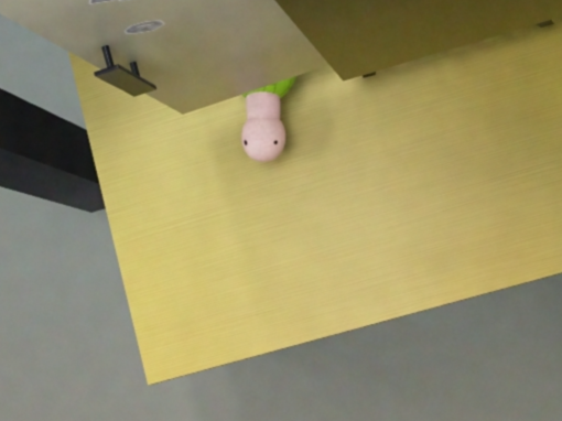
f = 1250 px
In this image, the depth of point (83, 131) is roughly 2.39 m.
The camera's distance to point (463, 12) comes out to 1.53 m.
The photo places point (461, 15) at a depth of 1.55 m.
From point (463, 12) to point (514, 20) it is 0.14 m.
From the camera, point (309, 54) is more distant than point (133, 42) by 0.28 m.
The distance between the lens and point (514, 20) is 1.64 m.
